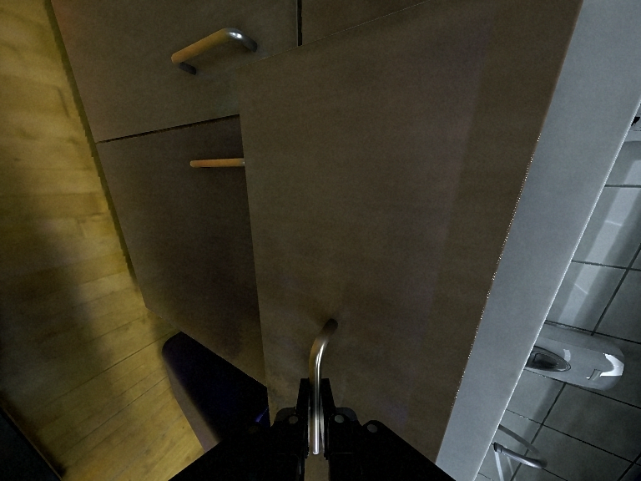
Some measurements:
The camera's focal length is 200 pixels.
Determine whether the point at 231,398 is positioned farther from the camera than the point at 441,148. Answer yes or no.
=> Yes.
Depth of the point at 284,210 from the viewer? Report lengths in centimeters. Number only.
=> 13.3
Which is nearer to us in this shot, the point at 606,149 or the faucet spout near 503,451?
=> point at 606,149
Which has the larger depth value, the point at 626,179 or the point at 362,256?
=> point at 626,179
If I'm looking through this camera, how far away is the point at 457,314? Report lengths in centimeters. Number only.
=> 9.8
